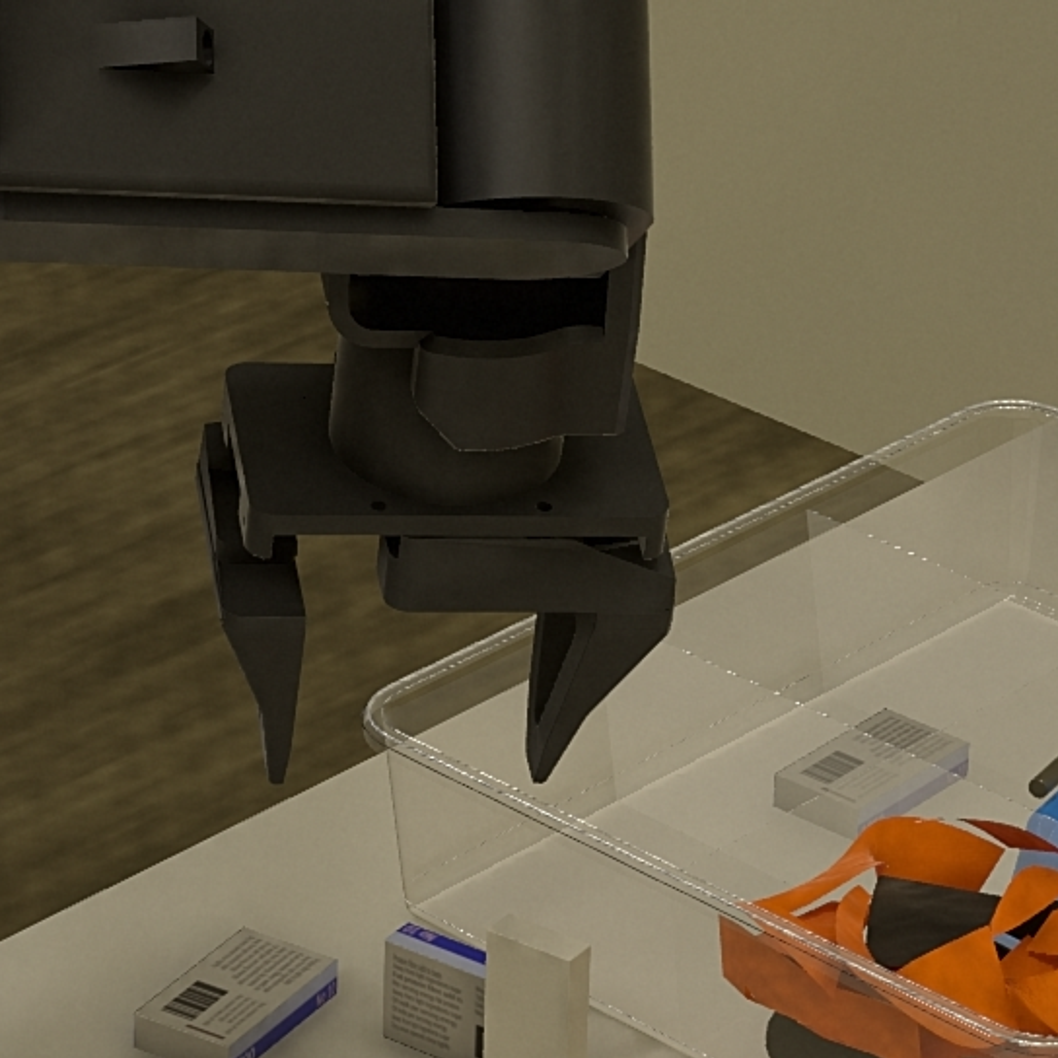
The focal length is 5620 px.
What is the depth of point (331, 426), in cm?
135.5
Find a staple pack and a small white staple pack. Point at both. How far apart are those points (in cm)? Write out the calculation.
Staple pack: at (247, 969), depth ≈ 150.6 cm
Small white staple pack: at (524, 952), depth ≈ 144.2 cm
Gap in the image plane ≈ 7.4 cm
Depth gap = 150.6 − 144.2 = 6.4 cm
Distance = √(gap in the image plane² + depth gap²) = √(7.4² + 6.4²) = 9.8 cm
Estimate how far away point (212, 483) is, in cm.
137.6
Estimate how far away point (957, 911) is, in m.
1.469
